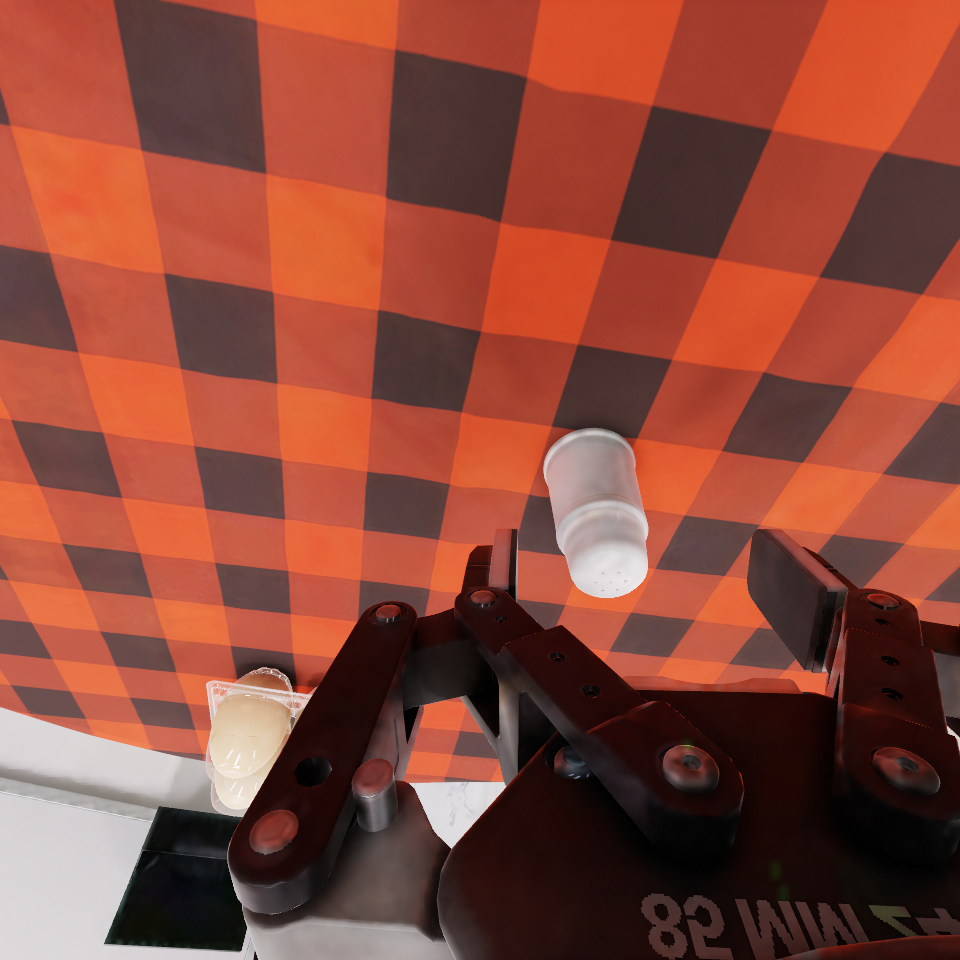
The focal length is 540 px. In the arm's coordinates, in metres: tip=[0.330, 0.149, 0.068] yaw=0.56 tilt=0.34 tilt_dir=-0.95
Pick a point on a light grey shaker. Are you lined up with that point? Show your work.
Light grey shaker: pixel (599, 465)
Going straight down, the gripper lands at: (595, 404)
Gap right in the picture ≈ 0.000 m
Gap up in the picture ≈ -0.013 m
Picture right, in the arm's axes = (cos(yaw), sin(yaw)) = (cos(0.56), sin(0.56)) = (0.847, 0.531)
Picture up, in the arm's axes = (-sin(yaw), cos(yaw)) = (-0.531, 0.847)
Move = gap right · picture right + gap up · picture up = 0.000 · (0.847, 0.531) + (-0.013) · (-0.531, 0.847) = (0.007, -0.011) m
Goal = tip + move = (0.330, 0.149) + (0.007, -0.011) = (0.337, 0.138) m
Distance to move = √(0.007² + (-0.011)²) = 0.013 m
Lined up (within 0.02 m)? 0.013 < 0.02, so yes
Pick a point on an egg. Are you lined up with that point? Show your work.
Egg: pixel (243, 719)
Going straight down, the gripper lands at: (595, 404)
Gap right in the picture ≈ -0.201 m
Gap up in the picture ≈ -0.187 m
Picture right, in the arm's axes = (cos(yaw), sin(yaw)) = (cos(0.56), sin(0.56)) = (0.847, 0.531)
Picture up, in the arm's axes = (-sin(yaw), cos(yaw)) = (-0.531, 0.847)
Move = gap right · picture right + gap up · picture up = -0.201 · (0.847, 0.531) + (-0.187) · (-0.531, 0.847) = (-0.071, -0.265) m
Goal = tip + move = (0.330, 0.149) + (-0.071, -0.265) = (0.259, -0.116) m
Distance to move = √((-0.071)² + (-0.265)²) = 0.274 m
Lined up (within 0.02 m)? 0.274 ≥ 0.02, so no
